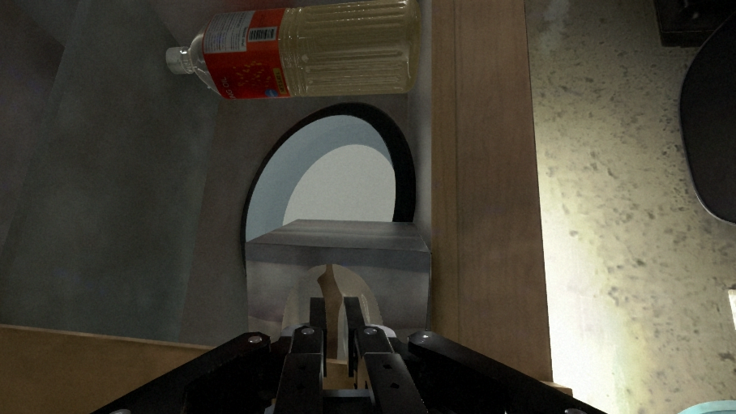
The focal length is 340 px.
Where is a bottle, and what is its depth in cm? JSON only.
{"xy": [263, 60], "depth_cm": 37.1}
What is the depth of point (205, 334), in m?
0.510
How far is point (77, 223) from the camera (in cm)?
33.8
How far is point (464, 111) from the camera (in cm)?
23.7
